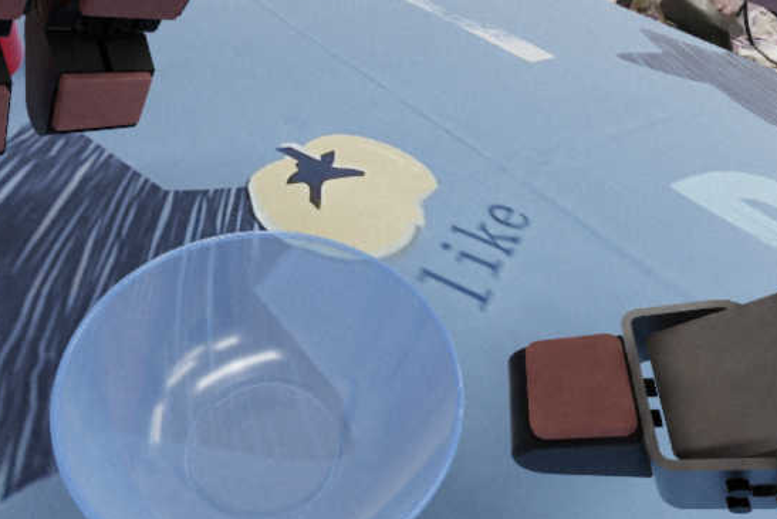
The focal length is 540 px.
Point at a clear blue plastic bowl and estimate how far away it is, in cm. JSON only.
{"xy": [317, 387], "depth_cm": 17.6}
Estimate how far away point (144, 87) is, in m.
0.152
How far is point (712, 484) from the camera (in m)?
0.099
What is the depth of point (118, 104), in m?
0.151
